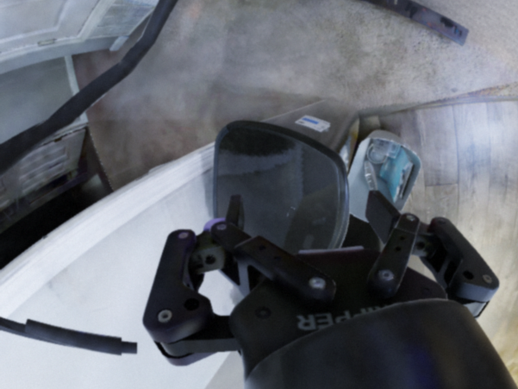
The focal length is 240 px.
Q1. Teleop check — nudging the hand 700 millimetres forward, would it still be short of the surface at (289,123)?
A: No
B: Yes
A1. A

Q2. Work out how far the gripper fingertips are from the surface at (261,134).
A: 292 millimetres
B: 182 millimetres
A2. A

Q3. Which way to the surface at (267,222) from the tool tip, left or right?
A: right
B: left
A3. B

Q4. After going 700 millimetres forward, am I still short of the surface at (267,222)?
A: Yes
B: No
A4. B

